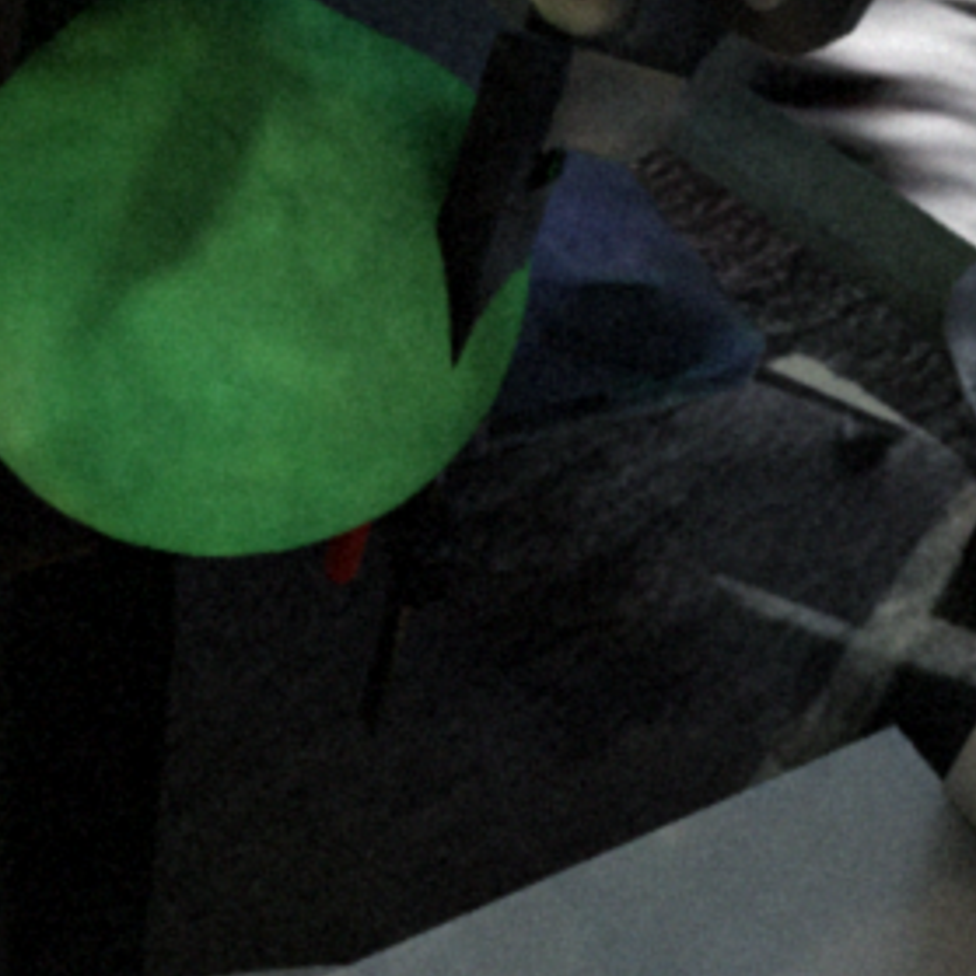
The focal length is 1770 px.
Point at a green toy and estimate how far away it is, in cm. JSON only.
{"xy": [239, 285], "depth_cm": 16.7}
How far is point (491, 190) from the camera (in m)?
0.177
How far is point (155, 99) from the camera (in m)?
0.170
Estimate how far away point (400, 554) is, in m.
0.819
